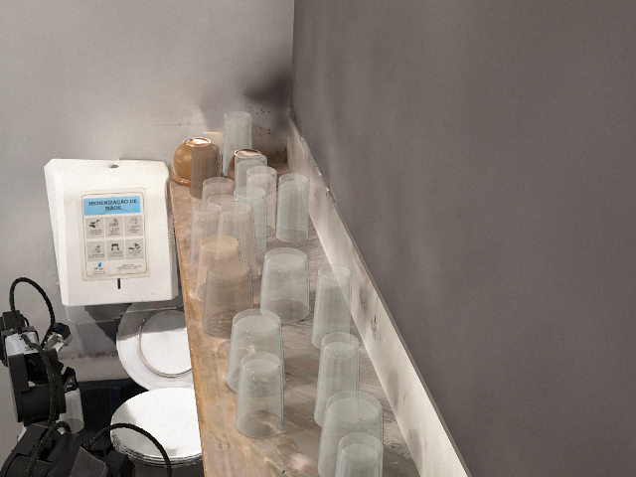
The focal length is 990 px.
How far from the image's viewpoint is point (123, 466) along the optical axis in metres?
1.961

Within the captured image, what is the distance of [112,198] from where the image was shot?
2240 mm

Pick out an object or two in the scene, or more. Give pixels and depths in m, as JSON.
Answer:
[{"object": "glass", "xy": [296, 213], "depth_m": 1.995}, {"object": "white dispenser", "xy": [96, 230], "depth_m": 2.258}]

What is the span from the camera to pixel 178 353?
2492 millimetres

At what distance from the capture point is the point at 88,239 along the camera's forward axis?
226.2 centimetres

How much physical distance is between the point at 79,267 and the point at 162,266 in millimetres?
188

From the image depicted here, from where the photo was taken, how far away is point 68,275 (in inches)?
89.98

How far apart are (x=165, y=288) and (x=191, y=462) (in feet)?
1.347

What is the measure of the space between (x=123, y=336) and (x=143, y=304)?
0.094m

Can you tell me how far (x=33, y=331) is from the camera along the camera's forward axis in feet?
6.792

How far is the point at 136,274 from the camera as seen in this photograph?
91.43 inches

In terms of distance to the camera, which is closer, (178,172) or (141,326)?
(178,172)

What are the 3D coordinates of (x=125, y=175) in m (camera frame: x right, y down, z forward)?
(-0.441, -0.145, 2.279)

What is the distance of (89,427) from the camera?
2.382m

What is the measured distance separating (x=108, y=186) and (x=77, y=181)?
7.1 centimetres

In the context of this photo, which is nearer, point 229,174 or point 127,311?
point 229,174

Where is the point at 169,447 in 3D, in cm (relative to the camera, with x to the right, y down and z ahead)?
(-33.9, 47.8, 227.1)
